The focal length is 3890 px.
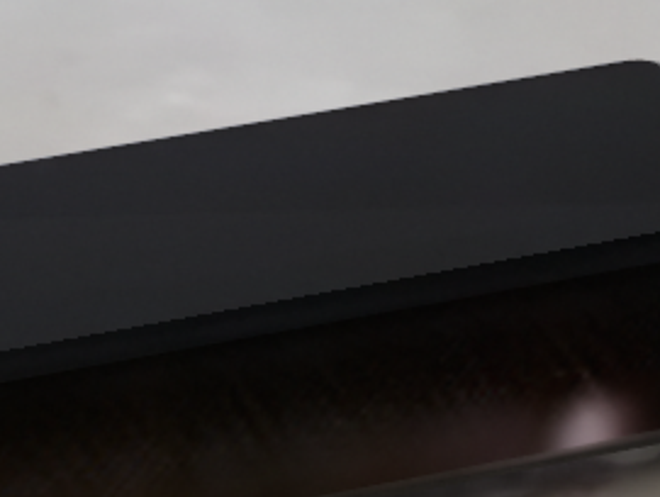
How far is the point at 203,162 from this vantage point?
48.9 cm

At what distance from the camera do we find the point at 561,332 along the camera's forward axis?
45.9 centimetres

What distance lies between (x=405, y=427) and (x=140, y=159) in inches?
2.25

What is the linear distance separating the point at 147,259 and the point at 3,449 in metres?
0.036

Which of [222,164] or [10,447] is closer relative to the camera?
[10,447]

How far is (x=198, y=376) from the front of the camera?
0.444 m

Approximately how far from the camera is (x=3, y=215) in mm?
475

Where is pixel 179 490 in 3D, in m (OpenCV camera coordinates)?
(-0.017, 0.028, 0.448)

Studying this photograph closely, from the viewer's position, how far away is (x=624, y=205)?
1.554 feet

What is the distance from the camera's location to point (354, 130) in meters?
0.497

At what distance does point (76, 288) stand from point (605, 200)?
67 mm

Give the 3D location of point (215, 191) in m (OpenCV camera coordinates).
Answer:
(-0.014, -0.007, 0.481)

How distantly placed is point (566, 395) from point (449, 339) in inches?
0.71

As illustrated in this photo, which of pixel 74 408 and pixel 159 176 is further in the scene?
pixel 159 176

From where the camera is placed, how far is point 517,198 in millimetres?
476

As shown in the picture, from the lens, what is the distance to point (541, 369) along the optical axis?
46.0cm

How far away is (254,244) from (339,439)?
0.028 m

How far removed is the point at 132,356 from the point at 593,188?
0.069 m

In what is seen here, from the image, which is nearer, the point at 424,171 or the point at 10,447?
the point at 10,447

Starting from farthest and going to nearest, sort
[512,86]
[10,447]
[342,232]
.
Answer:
[512,86] > [342,232] > [10,447]

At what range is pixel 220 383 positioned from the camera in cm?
44.4

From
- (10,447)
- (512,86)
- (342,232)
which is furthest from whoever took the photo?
(512,86)

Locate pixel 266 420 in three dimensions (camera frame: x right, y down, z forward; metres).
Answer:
(-0.007, 0.020, 0.449)
